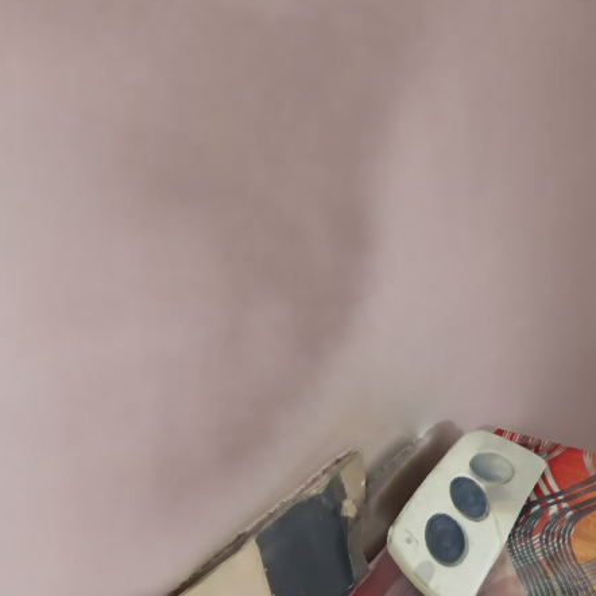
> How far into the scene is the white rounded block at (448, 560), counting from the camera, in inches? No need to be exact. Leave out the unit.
20
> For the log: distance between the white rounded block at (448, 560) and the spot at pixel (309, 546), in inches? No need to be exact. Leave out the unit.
5
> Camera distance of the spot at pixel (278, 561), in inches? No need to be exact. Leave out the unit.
19
